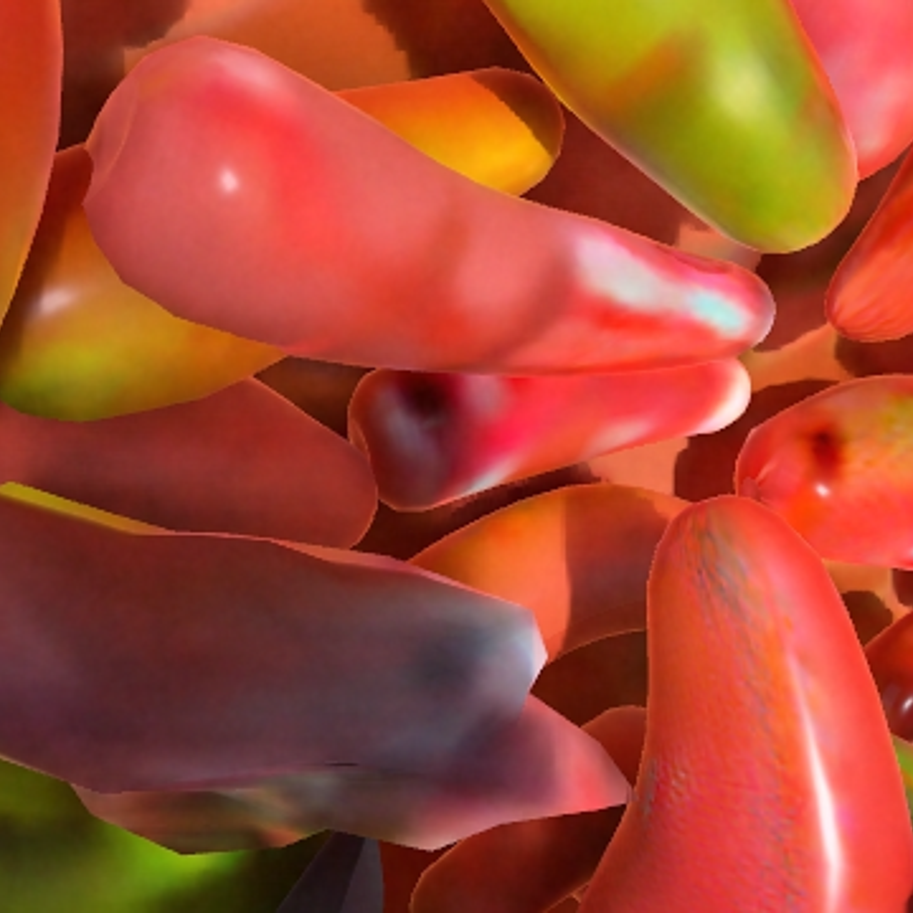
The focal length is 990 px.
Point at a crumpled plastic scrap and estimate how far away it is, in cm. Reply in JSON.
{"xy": [176, 721], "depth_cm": 7.2}
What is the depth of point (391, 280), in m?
0.098
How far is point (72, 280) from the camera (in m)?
0.090
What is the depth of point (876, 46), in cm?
11.7
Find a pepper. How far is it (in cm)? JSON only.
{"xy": [861, 485], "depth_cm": 14.8}
